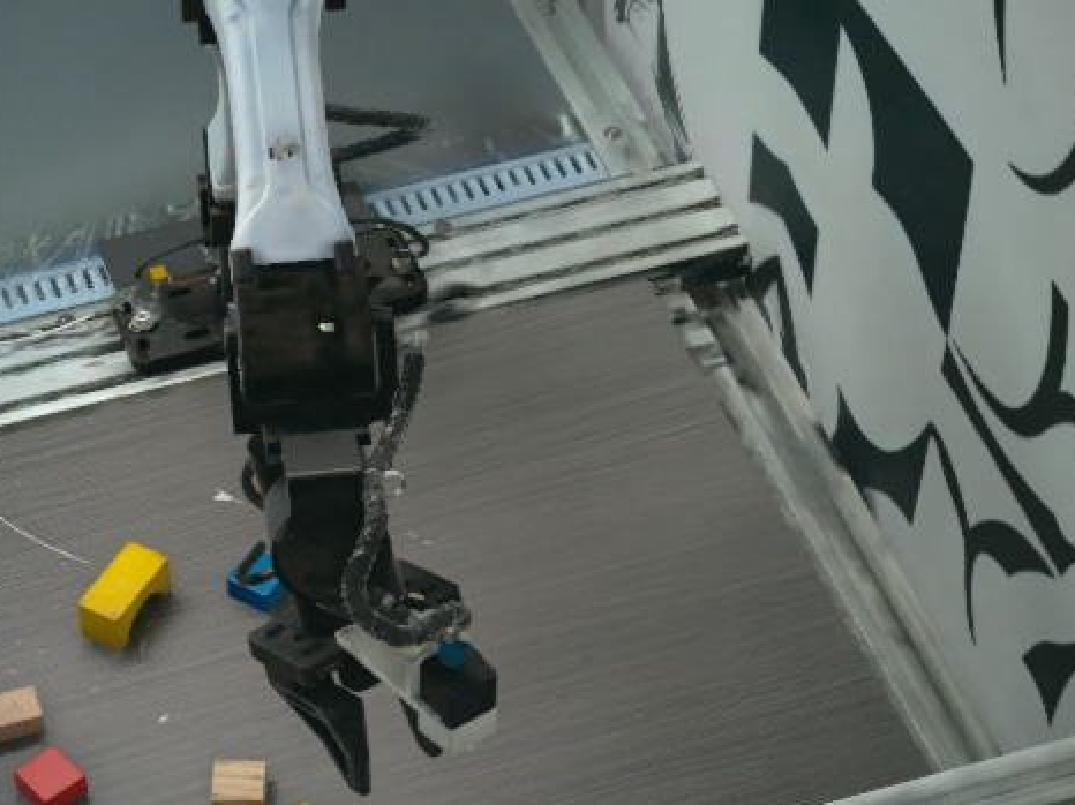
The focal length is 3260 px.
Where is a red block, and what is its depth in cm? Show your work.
Pixel: (56, 790)
Endpoints: (26, 797), (74, 765)
Size in pixels = √((74 - 26)² + (797 - 765)²) = 58 px
True size ≈ 3.3 cm
Distance = focal length · true size / size in pixels = 3260 · 3.3 / 58 = 185.5 cm
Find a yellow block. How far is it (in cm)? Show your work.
Pixel: (139, 573)
Endpoints: (90, 638), (158, 553)
Size in pixels = √((158 - 90)² + (638 - 553)²) = 109 px
True size ≈ 6.5 cm
Distance = focal length · true size / size in pixels = 3260 · 6.5 / 109 = 194.4 cm
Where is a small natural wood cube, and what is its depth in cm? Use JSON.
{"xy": [236, 778], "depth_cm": 185.5}
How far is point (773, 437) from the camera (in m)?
2.10
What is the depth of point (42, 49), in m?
2.31
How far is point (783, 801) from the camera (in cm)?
185.3
